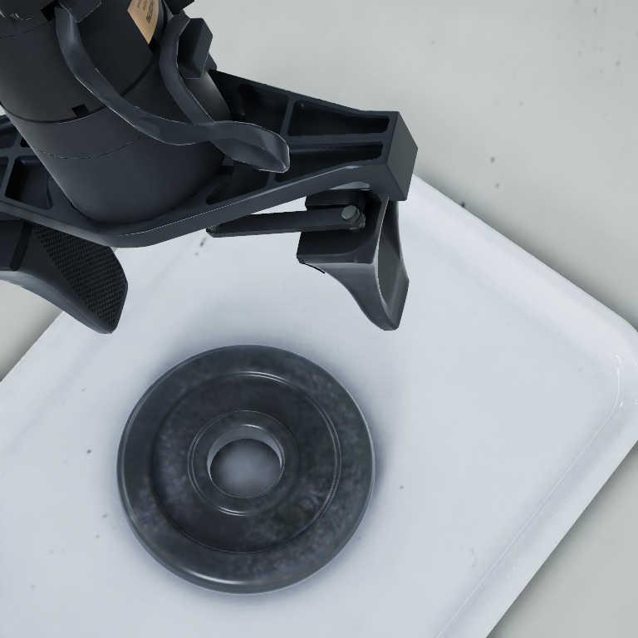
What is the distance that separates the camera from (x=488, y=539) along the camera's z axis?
913 mm

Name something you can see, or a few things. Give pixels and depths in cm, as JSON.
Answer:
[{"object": "black plate", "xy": [322, 491], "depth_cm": 90.8}]

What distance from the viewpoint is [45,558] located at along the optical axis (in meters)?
0.914

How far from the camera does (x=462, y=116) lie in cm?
98.2

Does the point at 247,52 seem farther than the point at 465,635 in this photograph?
Yes

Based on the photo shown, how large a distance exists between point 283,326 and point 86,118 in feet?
0.742

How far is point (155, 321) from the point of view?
948 millimetres

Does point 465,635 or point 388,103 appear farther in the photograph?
point 388,103

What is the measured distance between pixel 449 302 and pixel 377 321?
12.4 cm

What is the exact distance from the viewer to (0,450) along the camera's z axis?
3.050ft

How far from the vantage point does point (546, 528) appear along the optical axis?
2.969 ft

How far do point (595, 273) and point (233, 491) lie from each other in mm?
160

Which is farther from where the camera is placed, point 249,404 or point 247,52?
point 247,52

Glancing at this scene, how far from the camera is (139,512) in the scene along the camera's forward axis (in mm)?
904

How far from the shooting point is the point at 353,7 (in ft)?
3.286

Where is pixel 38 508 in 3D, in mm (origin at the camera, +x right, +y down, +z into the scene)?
(-102, 69, 922)

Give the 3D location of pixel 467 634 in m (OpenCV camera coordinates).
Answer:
(0.052, 0.111, 0.891)

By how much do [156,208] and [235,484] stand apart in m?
0.180
